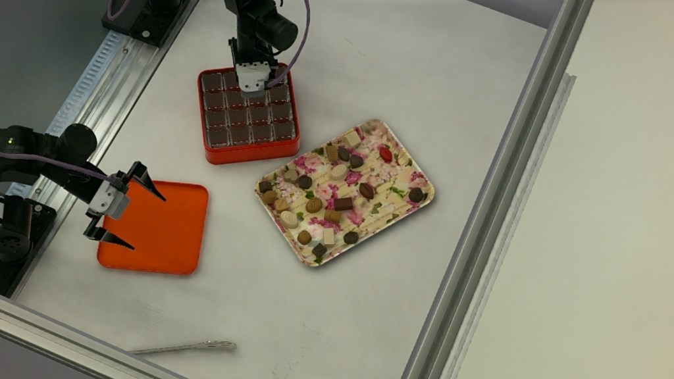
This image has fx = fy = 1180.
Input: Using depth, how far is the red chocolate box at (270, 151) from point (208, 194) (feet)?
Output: about 0.5 feet
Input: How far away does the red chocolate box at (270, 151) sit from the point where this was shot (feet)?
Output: about 7.5 feet
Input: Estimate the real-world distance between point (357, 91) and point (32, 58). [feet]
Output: about 2.2 feet
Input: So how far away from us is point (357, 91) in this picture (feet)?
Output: about 7.8 feet
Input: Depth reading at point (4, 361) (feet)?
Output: about 4.7 feet
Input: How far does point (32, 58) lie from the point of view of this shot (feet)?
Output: about 7.9 feet
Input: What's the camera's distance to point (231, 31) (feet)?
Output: about 8.0 feet
